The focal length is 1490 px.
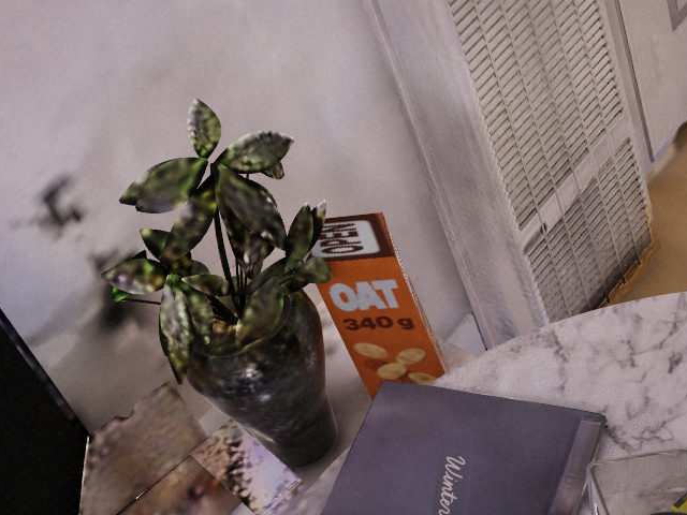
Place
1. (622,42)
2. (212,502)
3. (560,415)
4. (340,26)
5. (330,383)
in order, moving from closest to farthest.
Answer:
(560,415), (212,502), (330,383), (340,26), (622,42)

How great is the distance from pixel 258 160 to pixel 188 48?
0.425 metres

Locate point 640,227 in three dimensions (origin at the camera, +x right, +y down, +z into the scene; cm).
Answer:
(56.1, -5.6, 280.7)

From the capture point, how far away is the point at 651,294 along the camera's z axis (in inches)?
110.86

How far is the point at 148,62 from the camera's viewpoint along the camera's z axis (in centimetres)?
201.6

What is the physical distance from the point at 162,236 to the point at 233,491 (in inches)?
12.59

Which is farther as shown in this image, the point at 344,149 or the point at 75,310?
the point at 344,149

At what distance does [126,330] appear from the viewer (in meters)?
2.125

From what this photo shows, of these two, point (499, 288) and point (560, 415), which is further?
point (499, 288)

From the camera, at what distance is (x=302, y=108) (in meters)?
2.262

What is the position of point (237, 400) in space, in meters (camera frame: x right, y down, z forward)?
(-0.128, 0.173, 1.800)

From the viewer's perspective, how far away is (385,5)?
2.280m

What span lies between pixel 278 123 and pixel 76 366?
18.62 inches

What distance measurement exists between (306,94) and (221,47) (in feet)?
0.653

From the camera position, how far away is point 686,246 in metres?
2.877

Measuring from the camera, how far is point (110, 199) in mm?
2034

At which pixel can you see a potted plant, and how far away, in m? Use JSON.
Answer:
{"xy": [254, 357], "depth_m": 1.760}

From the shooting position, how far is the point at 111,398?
214.1cm
